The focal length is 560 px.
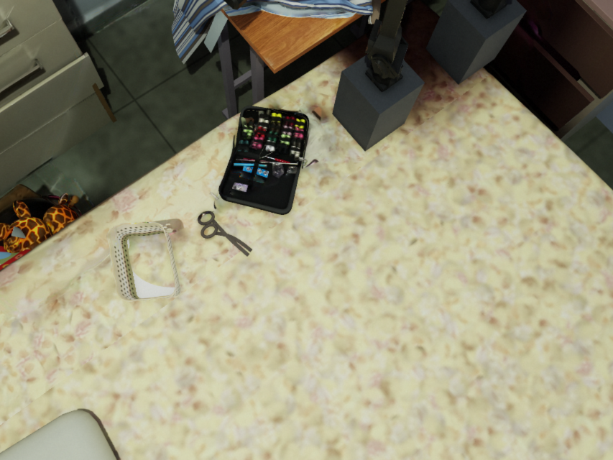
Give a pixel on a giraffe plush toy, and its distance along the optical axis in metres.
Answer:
[13, 238], 1.540 metres

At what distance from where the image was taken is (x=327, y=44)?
2.27 metres

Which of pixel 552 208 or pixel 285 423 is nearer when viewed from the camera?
pixel 285 423

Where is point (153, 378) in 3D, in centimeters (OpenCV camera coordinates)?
(-34.9, 33.8, 126.4)

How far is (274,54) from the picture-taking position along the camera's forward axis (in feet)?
4.34

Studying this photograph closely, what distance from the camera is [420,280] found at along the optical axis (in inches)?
54.24

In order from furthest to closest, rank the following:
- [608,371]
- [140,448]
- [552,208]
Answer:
1. [552,208]
2. [608,371]
3. [140,448]

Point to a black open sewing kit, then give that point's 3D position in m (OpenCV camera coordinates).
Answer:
(262, 192), at (-0.111, -0.093, 1.406)

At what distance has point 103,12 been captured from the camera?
2.19 m

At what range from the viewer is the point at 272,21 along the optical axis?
135.0 centimetres

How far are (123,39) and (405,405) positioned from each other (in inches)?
69.82

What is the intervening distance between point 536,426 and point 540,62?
3.297ft

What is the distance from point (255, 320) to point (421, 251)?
1.465ft

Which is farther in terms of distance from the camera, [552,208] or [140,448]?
[552,208]

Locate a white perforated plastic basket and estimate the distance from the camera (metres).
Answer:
[141,291], 1.312 metres

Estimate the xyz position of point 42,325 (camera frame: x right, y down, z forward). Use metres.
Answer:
(-0.613, 0.221, 1.282)

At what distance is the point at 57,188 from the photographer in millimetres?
2025

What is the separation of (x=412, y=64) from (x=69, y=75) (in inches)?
41.94

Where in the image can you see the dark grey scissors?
(215,231)

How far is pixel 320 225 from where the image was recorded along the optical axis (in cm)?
140.2

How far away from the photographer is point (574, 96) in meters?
1.61
